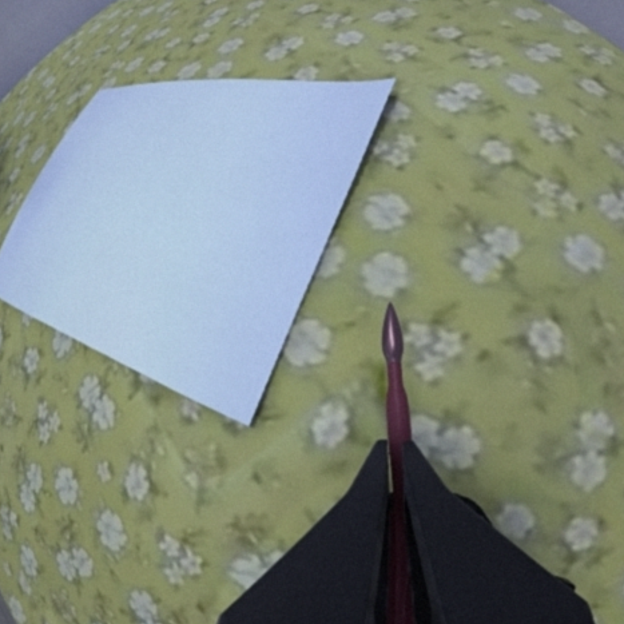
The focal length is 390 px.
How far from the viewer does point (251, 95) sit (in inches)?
9.67

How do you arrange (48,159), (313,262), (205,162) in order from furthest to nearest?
(48,159) > (205,162) > (313,262)

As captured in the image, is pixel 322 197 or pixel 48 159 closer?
pixel 322 197

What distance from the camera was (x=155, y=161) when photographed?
0.25 m

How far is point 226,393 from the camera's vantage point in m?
0.18

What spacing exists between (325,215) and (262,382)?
0.285 ft

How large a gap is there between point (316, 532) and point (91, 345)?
0.20 meters

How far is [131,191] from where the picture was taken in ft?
0.80

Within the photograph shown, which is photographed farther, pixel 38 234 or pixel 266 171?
pixel 38 234

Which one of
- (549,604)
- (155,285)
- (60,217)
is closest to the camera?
(549,604)

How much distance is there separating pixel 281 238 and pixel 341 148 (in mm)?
61

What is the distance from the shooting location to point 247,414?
0.17 m

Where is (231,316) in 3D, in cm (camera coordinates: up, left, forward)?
(-0.1, 3.9, 19.1)

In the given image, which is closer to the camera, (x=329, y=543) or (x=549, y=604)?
(x=549, y=604)

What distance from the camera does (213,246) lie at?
0.21 metres

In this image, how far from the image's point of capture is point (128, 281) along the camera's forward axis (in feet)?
0.71

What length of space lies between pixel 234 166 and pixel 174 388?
131mm

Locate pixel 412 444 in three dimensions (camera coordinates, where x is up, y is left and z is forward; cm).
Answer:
(-3.5, -2.6, 9.8)

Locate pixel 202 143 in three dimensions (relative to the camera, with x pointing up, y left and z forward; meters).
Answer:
(0.112, 0.074, 0.240)

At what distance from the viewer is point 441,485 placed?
0.234 ft

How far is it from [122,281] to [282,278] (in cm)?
10.3

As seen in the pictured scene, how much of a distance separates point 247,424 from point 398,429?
87 millimetres

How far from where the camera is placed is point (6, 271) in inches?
10.34
